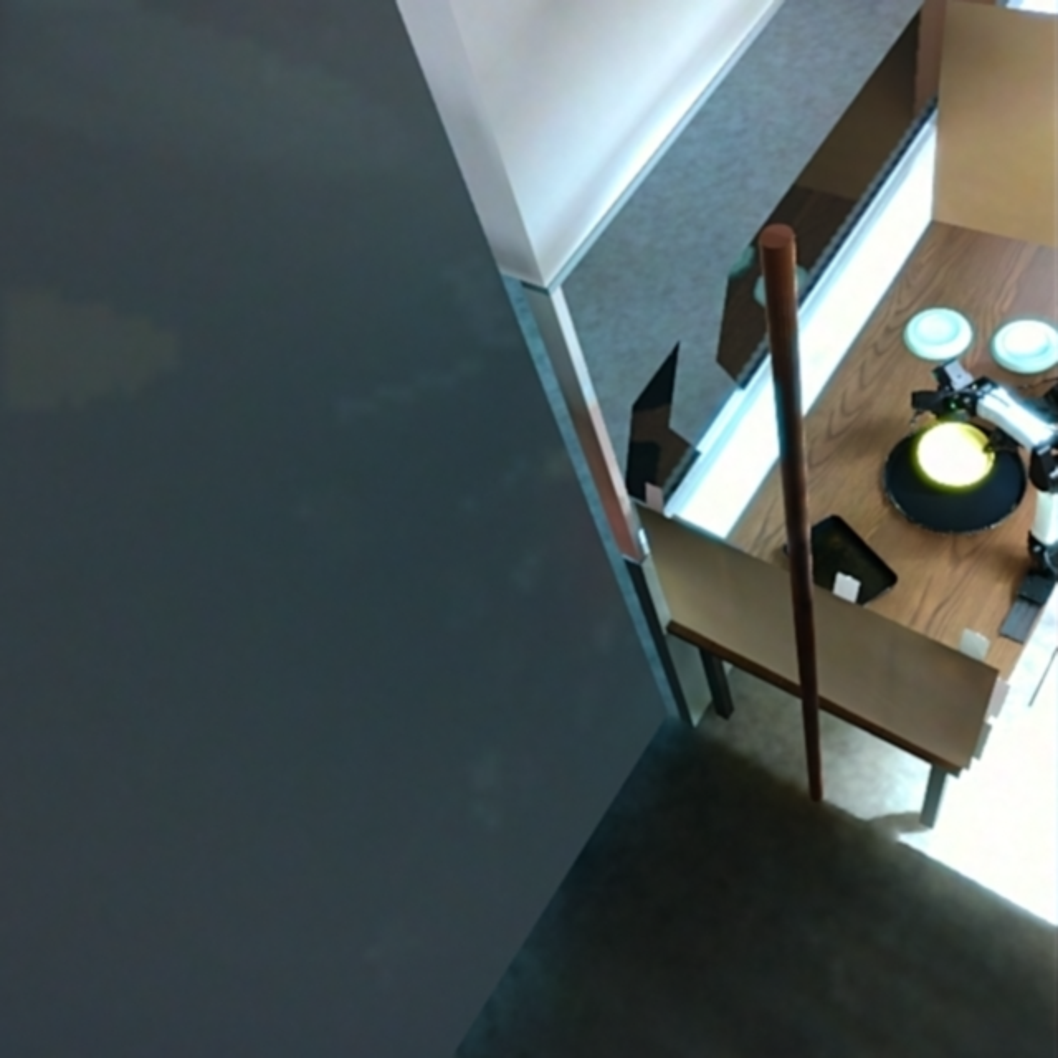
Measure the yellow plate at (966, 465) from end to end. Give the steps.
Actual span ~ 18.4 cm
Edge pixels: (930, 429), (980, 479)
Span in pixels = sqrt((980 - 930)**2 + (479 - 429)**2) = 71 px
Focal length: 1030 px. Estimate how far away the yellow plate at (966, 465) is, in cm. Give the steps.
Distance from the camera = focal length * actual span / span in pixels = 1030 * 18.4 / 71 = 266.9 cm
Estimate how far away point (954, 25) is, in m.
2.71
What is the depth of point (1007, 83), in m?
2.75
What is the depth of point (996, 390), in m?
2.36
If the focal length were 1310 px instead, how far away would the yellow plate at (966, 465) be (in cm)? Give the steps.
Distance from the camera = focal length * actual span / span in pixels = 1310 * 18.4 / 71 = 339.5 cm
